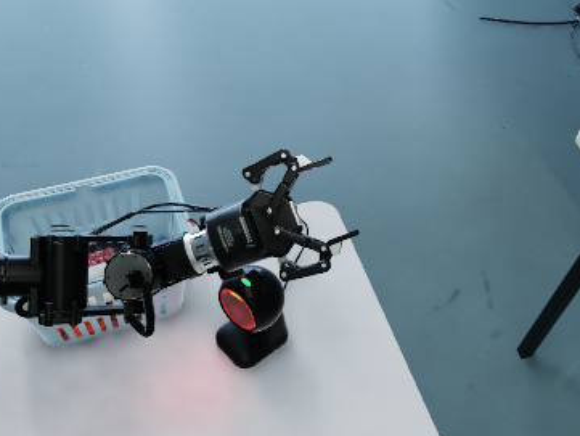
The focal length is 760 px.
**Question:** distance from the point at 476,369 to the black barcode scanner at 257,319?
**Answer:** About 1.10 m apart.

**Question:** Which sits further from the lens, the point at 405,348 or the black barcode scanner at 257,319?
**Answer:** The point at 405,348 is the farther one.

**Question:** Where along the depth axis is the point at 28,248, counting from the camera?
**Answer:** 1.25 m, roughly.

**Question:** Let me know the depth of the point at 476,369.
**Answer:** The camera is 2.03 m from the point at 476,369.

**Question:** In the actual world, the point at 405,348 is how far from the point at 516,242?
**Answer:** Estimated: 0.54 m.

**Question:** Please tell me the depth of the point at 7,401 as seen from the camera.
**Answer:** About 1.15 m.

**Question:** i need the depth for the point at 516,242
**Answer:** Roughly 2.32 m.

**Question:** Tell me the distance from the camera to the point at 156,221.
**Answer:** I'd say 1.30 m.

